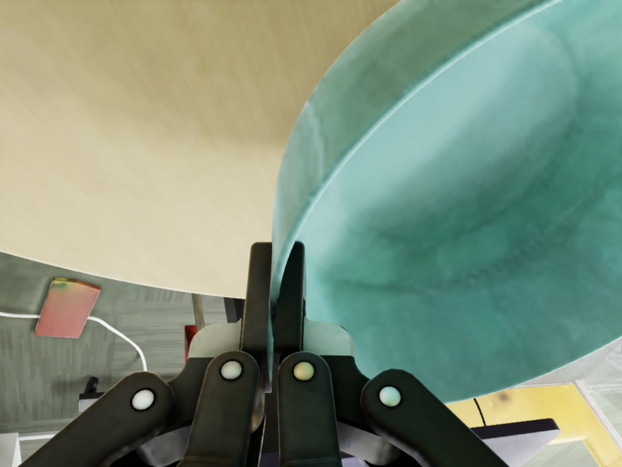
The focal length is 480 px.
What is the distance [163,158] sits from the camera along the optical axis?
0.692 feet

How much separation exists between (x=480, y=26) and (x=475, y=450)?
8.0 cm

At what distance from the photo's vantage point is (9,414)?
1542 millimetres

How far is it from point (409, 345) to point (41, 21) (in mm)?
186

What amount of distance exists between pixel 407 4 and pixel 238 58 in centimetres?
8.9

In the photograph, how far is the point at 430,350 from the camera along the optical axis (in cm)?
21.2

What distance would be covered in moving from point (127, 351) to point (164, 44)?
57.33 inches

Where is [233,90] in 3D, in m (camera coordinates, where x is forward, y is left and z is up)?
(0.198, 0.032, 0.058)

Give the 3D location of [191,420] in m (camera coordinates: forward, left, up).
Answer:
(0.104, 0.026, -0.040)

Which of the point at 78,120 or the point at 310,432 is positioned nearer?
the point at 310,432

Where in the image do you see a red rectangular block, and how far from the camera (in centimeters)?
(78,303), 126.4 centimeters

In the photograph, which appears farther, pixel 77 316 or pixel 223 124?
pixel 77 316

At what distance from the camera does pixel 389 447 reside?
0.105 meters

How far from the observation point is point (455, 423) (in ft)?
0.319

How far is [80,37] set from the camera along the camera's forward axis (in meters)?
0.170

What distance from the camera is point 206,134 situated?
208mm

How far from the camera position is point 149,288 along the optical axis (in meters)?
1.314
